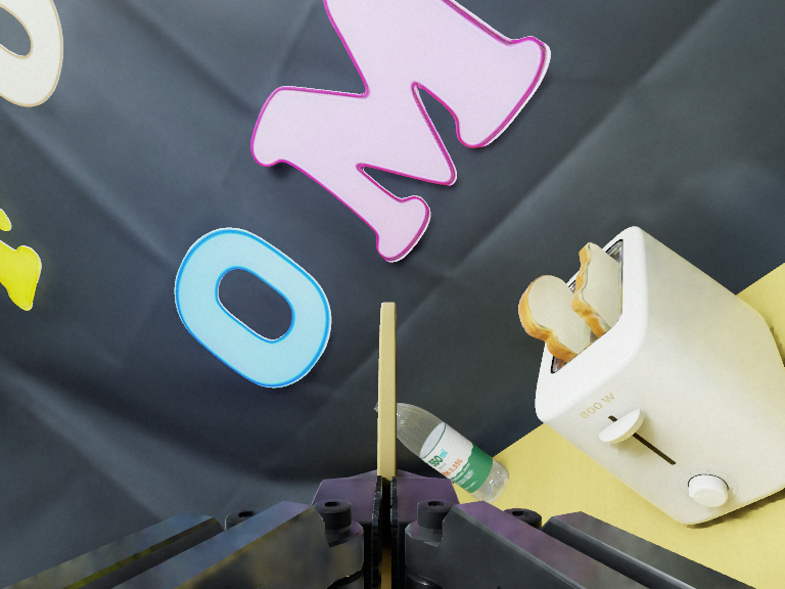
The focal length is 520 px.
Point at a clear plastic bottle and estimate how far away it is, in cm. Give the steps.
Pixel: (453, 463)
Edges: (435, 468), (460, 434)
Size in pixels = √((460 - 435)² + (468 - 434)²) = 42 px
Physical size ≈ 6.1 cm
Depth = focal length × physical size / size in pixels = 520 × 6.1 / 42 = 75.5 cm
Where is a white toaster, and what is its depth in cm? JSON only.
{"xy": [672, 440], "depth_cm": 39.4}
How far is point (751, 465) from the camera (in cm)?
38.2
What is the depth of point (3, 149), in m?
1.007
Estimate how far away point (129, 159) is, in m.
0.891
